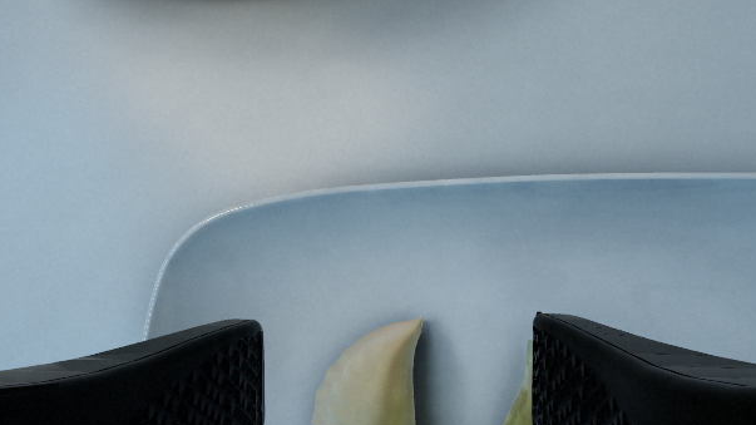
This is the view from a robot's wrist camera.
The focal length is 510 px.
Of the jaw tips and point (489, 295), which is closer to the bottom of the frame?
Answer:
the jaw tips
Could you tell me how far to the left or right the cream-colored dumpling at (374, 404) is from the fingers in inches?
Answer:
0.3 to the left
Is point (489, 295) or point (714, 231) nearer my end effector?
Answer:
point (489, 295)
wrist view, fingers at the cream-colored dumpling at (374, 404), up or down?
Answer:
down
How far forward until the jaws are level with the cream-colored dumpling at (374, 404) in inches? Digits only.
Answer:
1.3
